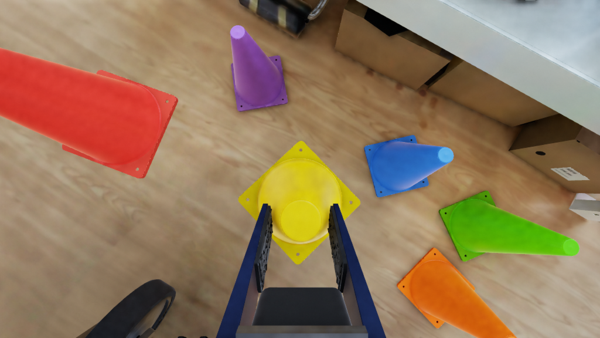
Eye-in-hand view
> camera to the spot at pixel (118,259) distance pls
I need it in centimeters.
48.3 centimetres.
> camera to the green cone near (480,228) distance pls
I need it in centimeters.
41.3 centimetres.
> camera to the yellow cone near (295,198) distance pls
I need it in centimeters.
12.6 centimetres.
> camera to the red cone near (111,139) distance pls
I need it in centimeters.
24.5 centimetres.
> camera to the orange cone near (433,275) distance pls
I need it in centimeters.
43.1 centimetres.
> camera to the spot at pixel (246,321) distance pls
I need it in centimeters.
9.0 centimetres.
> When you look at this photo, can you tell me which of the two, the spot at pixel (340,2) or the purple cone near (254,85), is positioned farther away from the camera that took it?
The spot at pixel (340,2).
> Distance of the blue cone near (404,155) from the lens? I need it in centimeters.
38.9 centimetres.
